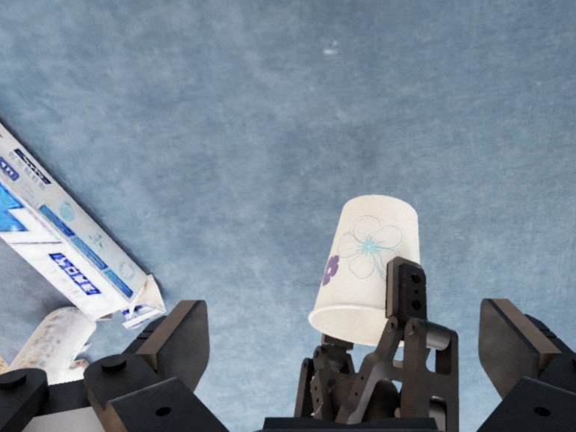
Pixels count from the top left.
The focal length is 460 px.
### If I'm looking through this camera, how far away is the paper cup @ x=355, y=276? Answer in centimeters. Roughly is fine. Reply in plain English.
Maybe 27 centimetres.

### How far away from the viewer does the spot at x=574, y=295 sit? Answer in centimeters. Roughly is fine. Reply in plain English.
Looks like 46 centimetres.

### So how far away from us is the spot at x=424, y=315 in this picture? Answer in centimeters. Roughly is fine. Reply in plain English.
Maybe 24 centimetres.

